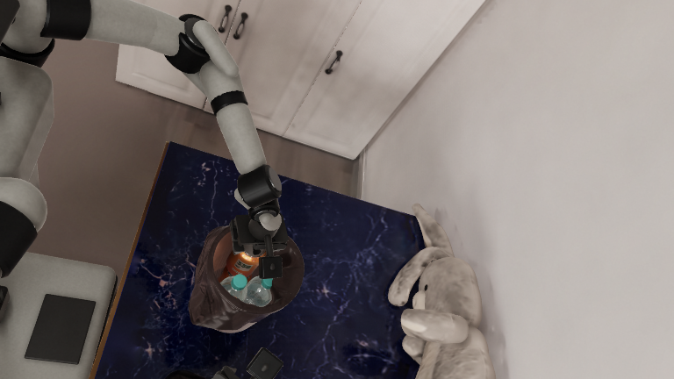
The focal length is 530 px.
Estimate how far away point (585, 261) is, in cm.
114.4
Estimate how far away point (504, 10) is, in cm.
178.8
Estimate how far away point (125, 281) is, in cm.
121.3
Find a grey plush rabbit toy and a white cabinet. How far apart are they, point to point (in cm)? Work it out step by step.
Grey plush rabbit toy: at (458, 299), depth: about 134.2 cm
White cabinet: at (384, 50), depth: about 209.1 cm
Difference across the image: about 84.2 cm
Depth difference = 209.1 - 134.2 = 74.9 cm
Total distance = sqrt(difference across the image^2 + depth difference^2) = sqrt(84.2^2 + 74.9^2) = 112.7 cm
